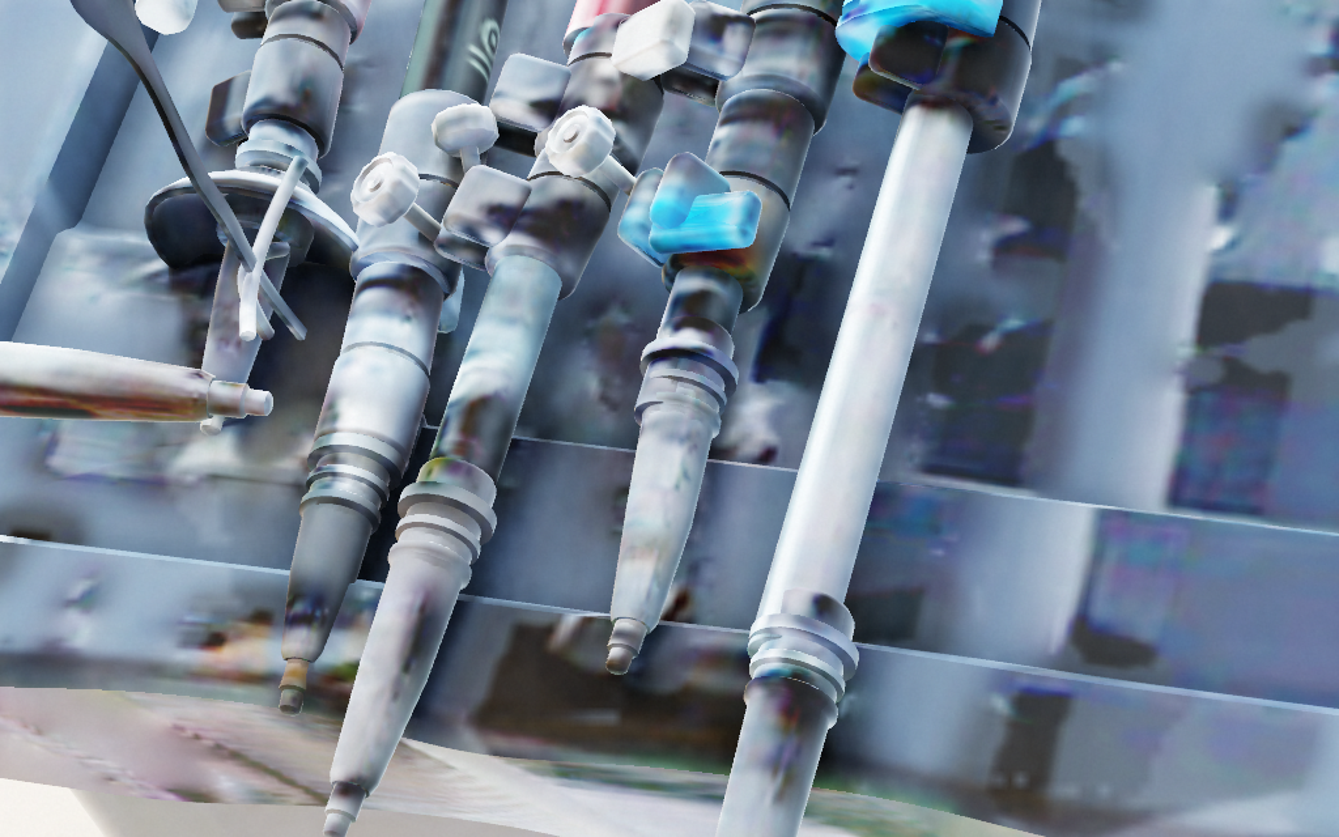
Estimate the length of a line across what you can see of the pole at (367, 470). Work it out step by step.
Real size ≈ 1.8 cm
Edges: (307, 458), (402, 478)
Size in the image = sqrt((402 - 307)^2 + (478 - 458)^2) = 97 px
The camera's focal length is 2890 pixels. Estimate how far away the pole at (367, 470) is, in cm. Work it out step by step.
Depth = focal length * real size / size in the image = 2890 * 1.8 / 97 = 53.6 cm
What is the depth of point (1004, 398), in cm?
56.8
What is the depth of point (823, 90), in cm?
57.6
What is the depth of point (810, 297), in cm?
58.6
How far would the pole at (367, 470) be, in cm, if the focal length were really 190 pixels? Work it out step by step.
Depth = focal length * real size / size in the image = 190 * 1.8 / 97 = 3.5 cm
